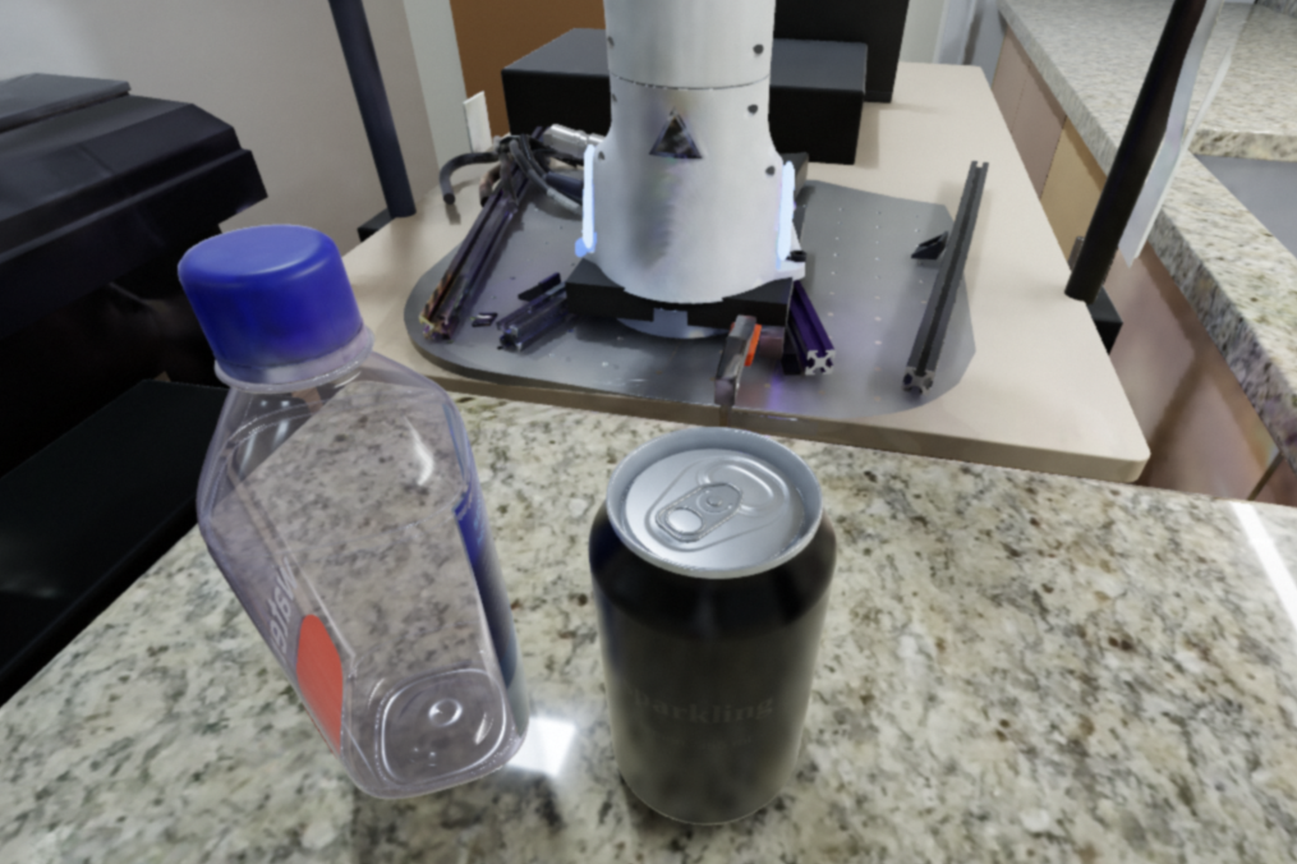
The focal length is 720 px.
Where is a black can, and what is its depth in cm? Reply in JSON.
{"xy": [700, 555], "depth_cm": 16.9}
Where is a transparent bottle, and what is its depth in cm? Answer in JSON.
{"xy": [329, 536], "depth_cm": 16.1}
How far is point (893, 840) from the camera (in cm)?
23.7
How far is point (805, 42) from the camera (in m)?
1.070
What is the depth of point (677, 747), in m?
0.200
